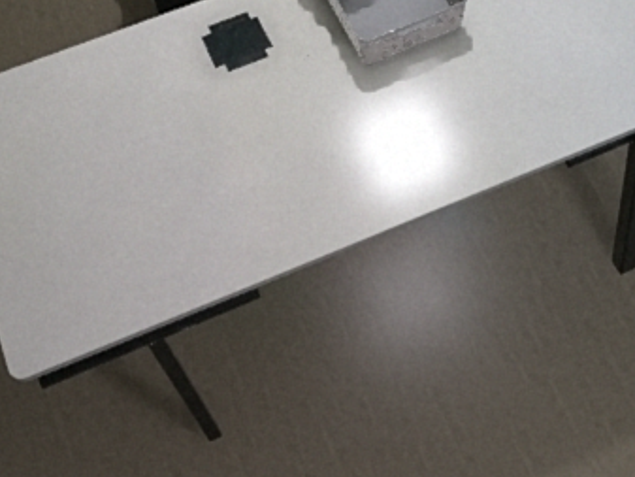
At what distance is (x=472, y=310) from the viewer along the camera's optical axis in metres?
3.23

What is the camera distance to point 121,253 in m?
2.50

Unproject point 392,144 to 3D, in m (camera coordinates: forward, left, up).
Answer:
(2.552, -0.173, 0.216)

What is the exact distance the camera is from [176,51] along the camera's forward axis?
2711 millimetres

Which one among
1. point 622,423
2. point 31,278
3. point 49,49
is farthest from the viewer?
point 49,49

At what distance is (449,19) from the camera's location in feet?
8.52

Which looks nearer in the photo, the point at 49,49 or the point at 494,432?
the point at 494,432

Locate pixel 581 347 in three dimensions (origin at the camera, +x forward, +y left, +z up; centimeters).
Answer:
(315.0, -75.1, -31.3)

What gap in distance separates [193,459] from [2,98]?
3.621 feet

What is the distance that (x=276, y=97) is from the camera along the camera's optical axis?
2633 millimetres

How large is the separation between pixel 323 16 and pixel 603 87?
2.307 ft

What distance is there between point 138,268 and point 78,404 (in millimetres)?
889

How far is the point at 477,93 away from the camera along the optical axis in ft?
8.49

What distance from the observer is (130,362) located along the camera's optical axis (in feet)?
10.70

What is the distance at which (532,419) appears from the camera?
3080 millimetres

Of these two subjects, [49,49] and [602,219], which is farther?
[49,49]

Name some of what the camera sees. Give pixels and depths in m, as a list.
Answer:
- grey container [421, 2]: 2.705 m

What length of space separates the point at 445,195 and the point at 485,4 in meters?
0.53
